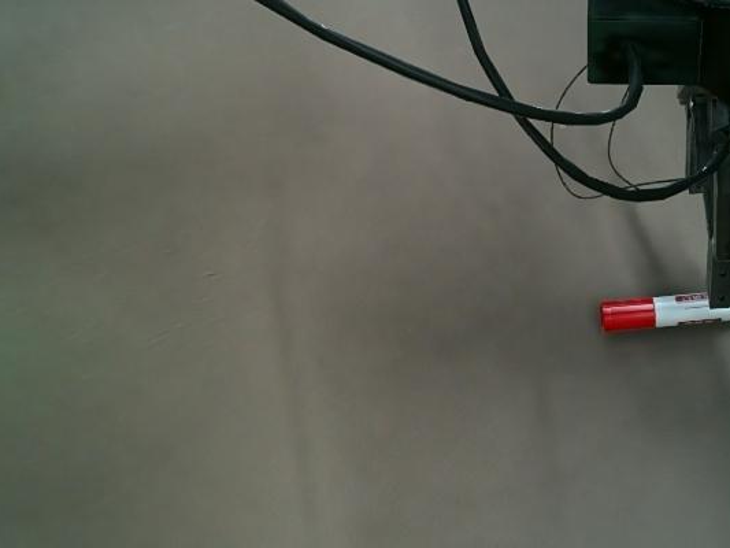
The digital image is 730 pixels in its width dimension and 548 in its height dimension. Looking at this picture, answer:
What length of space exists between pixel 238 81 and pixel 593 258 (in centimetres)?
30.2

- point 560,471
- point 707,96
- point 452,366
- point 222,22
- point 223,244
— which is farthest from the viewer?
point 222,22

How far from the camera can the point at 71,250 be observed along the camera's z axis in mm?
933

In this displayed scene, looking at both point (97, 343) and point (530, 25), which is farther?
point (530, 25)

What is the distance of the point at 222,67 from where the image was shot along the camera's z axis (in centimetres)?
104.3

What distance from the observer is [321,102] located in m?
1.002

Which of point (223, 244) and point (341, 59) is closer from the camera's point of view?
point (223, 244)

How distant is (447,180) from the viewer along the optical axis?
0.931m

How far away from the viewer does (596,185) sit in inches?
23.48

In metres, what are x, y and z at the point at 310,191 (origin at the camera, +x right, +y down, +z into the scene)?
(-0.035, -0.053, 0.941)

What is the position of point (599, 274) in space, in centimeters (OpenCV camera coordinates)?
(13.6, 0.0, 85.8)

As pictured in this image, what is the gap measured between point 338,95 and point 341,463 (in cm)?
31.0

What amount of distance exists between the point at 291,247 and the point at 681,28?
343mm

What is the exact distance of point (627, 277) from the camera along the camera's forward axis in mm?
853

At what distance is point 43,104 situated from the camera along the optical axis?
104.1 centimetres

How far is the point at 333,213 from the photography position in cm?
92.4

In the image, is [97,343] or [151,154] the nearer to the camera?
[97,343]

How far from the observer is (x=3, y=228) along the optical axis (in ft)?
3.137

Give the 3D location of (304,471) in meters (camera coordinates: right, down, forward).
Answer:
(-0.032, 0.105, 0.788)

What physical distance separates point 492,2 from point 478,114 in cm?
12.3

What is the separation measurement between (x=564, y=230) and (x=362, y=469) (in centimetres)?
20.5

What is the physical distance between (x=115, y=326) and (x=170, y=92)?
21.8cm

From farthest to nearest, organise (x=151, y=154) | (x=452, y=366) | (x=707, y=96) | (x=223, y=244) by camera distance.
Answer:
1. (x=151, y=154)
2. (x=223, y=244)
3. (x=452, y=366)
4. (x=707, y=96)
